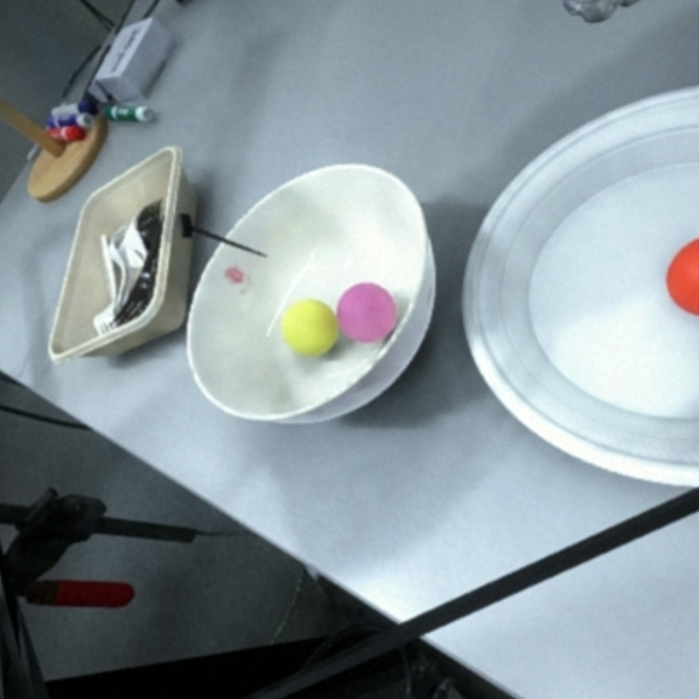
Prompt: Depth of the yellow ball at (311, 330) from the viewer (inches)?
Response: 12.5 inches

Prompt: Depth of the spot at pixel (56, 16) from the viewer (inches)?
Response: 54.3 inches

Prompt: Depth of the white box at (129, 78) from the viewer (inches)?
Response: 28.3 inches

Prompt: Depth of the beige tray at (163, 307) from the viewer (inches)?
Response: 16.9 inches

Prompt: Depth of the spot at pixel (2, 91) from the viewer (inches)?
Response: 52.0 inches

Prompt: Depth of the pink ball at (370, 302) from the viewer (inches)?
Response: 11.7 inches

